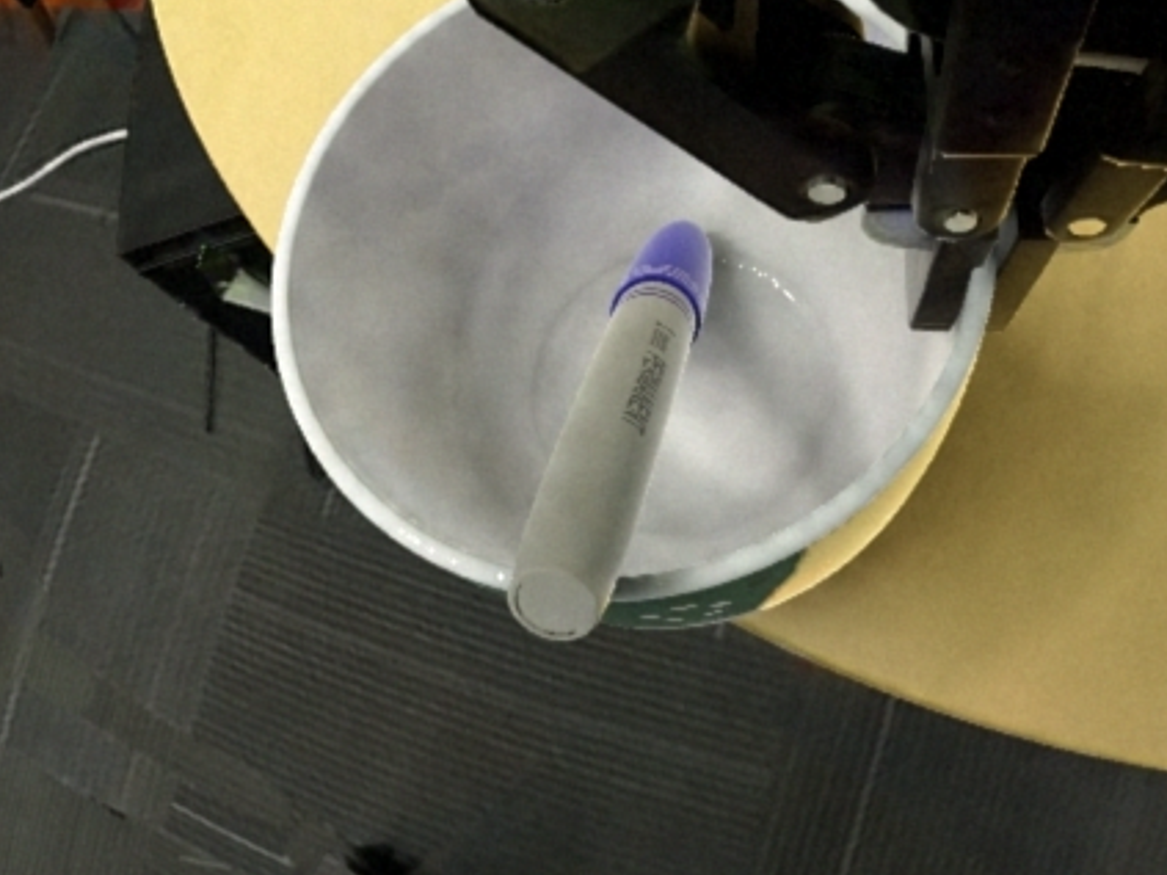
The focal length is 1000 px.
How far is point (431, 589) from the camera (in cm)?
96.2
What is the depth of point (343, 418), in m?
0.16
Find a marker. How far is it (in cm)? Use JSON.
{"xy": [575, 545], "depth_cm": 11.8}
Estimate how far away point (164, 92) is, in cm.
57.9
